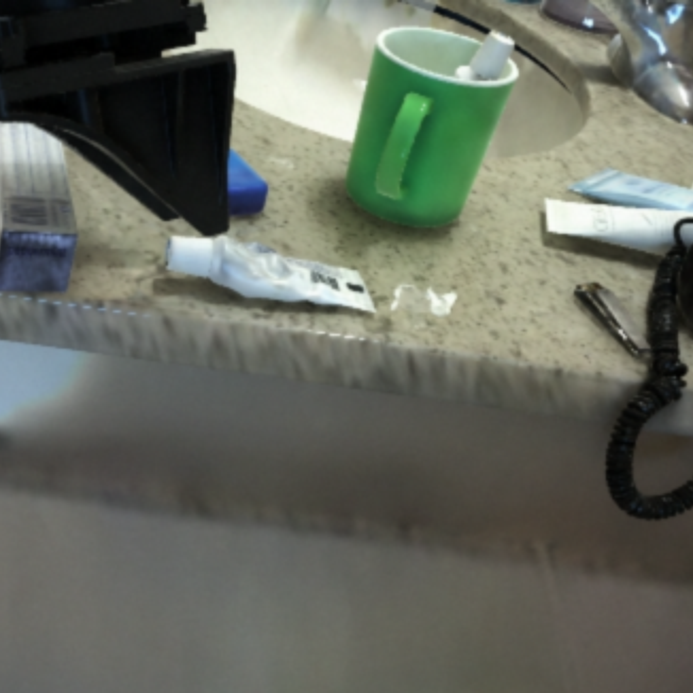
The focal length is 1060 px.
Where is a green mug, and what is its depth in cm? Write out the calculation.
Location: (434, 156)
Edge pixels: (405, 224), (453, 34)
Size in pixels = sqrt((453 - 405)^2 + (224 - 34)^2) = 196 px
Real size: about 11.1 cm
Depth = focal length * real size / size in pixels = 1060 * 11.1 / 196 = 60.0 cm
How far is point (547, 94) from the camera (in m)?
0.929
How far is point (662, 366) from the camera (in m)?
0.502
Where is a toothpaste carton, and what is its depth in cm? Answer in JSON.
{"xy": [24, 179], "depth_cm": 49.5}
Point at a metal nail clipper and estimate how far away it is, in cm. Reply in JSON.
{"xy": [611, 311], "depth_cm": 53.0}
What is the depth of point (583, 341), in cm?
52.4
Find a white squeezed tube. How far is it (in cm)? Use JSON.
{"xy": [307, 279], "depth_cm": 50.5}
